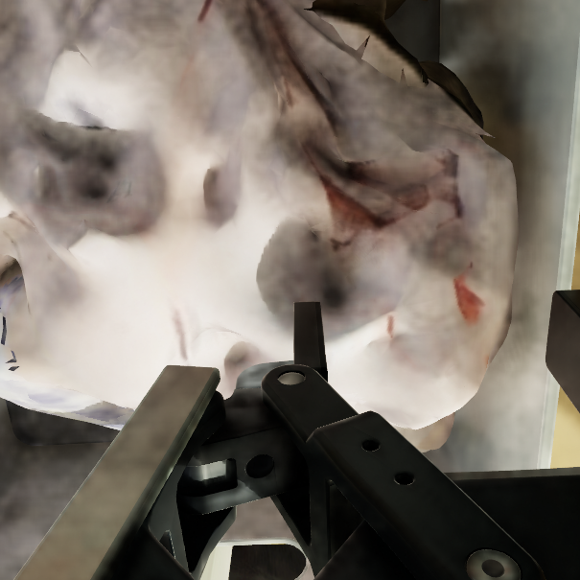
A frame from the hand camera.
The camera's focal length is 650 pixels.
depth of pixel column 37, row 562
A: 0.078 meters B: 0.138 meters
A
depth of pixel column 462, row 14
A: 0.202 meters B: 0.141 meters C: 0.289 meters
C
depth of pixel column 29, row 161
A: 0.207 meters B: 0.084 meters C: 0.132 meters
A
depth of pixel column 385, row 50
A: 0.055 meters B: 0.106 meters C: 0.204 meters
C
depth of pixel column 575, row 472
A: 0.297 meters B: 0.056 meters C: 0.098 meters D: 0.171 meters
C
